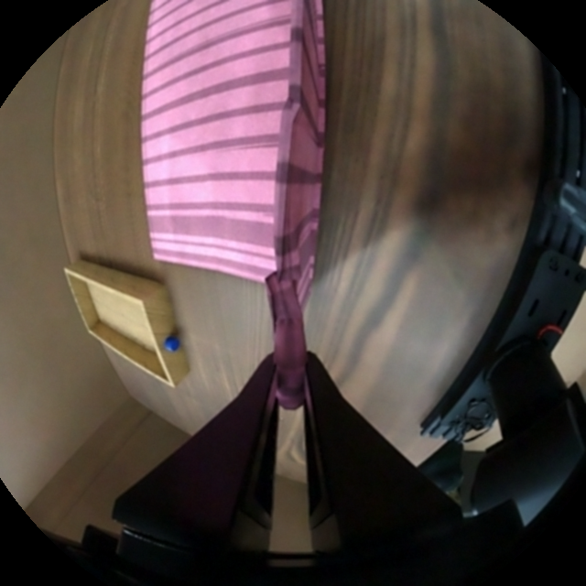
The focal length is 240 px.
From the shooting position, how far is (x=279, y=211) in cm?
7.7

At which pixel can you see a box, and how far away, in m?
(146, 309), 0.249 m

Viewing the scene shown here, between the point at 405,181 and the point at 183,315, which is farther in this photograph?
the point at 183,315

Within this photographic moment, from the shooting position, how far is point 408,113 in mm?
117

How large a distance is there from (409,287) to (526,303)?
3.86 inches

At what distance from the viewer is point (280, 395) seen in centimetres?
8.1

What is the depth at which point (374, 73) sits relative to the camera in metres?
0.109

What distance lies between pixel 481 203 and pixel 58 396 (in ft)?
2.813

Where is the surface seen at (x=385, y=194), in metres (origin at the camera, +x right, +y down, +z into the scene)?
(0.065, -0.070, 0.151)

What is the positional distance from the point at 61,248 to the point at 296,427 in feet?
2.016

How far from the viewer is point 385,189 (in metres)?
0.149

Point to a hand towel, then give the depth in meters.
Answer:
[206,88], 0.143 meters

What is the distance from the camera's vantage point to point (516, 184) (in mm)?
106

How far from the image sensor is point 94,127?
19.9 cm

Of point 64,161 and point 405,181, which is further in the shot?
point 64,161

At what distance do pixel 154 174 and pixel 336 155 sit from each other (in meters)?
0.186

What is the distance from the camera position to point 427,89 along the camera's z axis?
0.102 m

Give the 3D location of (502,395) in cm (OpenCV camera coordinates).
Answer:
(15.2, 7.4, 11.5)

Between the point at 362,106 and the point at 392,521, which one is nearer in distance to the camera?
the point at 392,521
